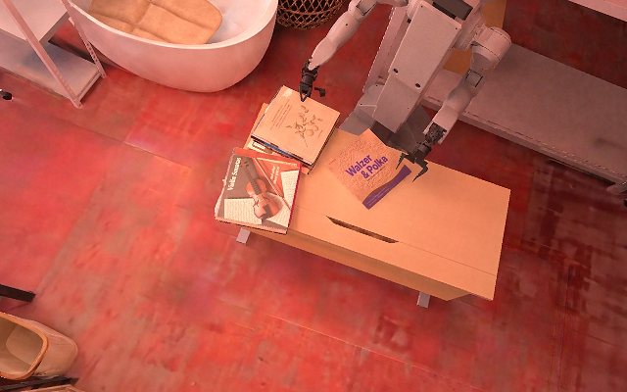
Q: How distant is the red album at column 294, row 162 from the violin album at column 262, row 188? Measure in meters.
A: 0.20 m
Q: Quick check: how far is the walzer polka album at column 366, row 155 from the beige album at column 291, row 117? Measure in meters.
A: 0.42 m
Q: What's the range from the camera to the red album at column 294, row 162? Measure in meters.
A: 2.01 m
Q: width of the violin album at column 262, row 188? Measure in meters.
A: 0.32 m
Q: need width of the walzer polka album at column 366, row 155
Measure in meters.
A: 0.31 m
